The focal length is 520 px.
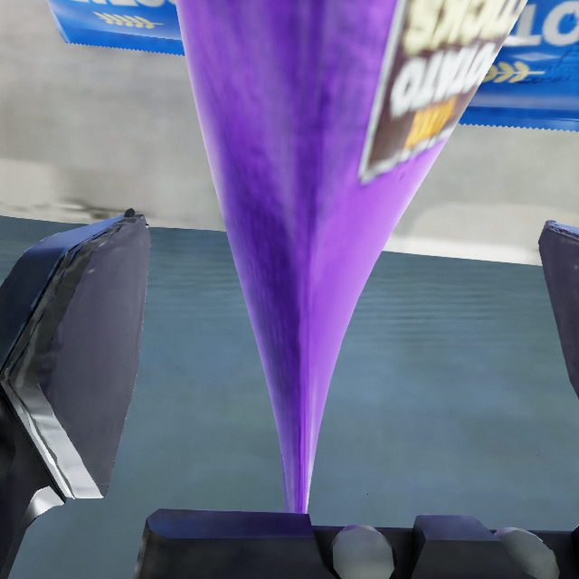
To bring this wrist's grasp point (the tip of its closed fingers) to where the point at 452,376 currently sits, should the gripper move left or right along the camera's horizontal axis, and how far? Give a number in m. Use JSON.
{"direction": "right", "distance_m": 0.100}

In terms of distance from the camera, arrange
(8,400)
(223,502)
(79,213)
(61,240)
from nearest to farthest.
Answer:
(8,400), (61,240), (223,502), (79,213)

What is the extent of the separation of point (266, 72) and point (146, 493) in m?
0.232

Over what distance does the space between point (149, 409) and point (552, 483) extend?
0.226 m

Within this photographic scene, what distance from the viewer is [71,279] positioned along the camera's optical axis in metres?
0.071

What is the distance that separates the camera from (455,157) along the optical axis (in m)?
0.451

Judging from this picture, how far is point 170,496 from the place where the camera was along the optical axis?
0.252m

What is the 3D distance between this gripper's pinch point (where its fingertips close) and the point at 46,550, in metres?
0.208

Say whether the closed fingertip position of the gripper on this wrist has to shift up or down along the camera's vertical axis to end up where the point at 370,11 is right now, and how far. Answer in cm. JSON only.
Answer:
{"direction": "up", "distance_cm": 2.3}

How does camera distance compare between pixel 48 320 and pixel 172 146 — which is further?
pixel 172 146

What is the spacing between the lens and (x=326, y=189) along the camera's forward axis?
72mm

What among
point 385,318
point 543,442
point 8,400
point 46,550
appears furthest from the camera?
point 385,318

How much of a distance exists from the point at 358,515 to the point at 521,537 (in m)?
0.237

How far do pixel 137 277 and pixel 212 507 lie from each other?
0.185 m

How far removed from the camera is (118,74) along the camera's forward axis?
44.8cm

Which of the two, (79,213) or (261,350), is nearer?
(261,350)

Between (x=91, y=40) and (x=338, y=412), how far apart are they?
332mm

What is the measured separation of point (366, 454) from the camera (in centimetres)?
28.3

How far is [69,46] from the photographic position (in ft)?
1.447

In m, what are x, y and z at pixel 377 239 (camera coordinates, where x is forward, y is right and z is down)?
(0.089, 0.015, -0.009)

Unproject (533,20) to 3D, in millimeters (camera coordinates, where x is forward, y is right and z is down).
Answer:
(262, 124, -137)

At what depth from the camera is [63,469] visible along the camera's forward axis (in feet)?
0.231

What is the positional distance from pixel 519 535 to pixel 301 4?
64mm

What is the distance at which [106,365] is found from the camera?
3.11 inches

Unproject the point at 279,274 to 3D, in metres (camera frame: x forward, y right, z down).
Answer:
(0.077, -0.002, -0.002)

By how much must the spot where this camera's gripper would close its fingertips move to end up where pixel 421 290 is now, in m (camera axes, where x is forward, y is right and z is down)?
(0.346, 0.105, 0.014)

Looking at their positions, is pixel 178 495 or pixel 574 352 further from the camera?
pixel 178 495
